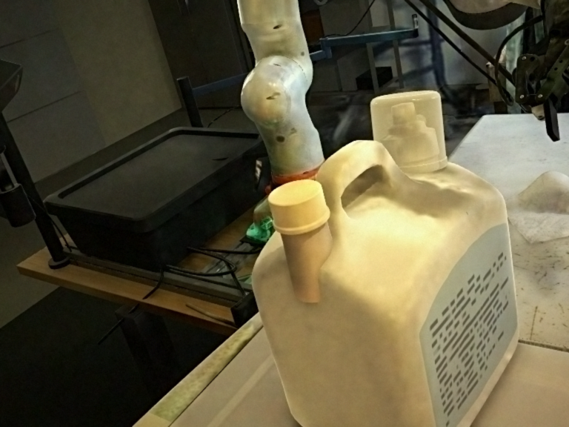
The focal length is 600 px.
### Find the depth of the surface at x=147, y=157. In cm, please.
156.8

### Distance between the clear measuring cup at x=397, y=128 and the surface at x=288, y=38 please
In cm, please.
66.6

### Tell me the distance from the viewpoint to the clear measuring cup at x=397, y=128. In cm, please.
51.9

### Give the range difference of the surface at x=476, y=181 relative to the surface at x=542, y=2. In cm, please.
-13.0

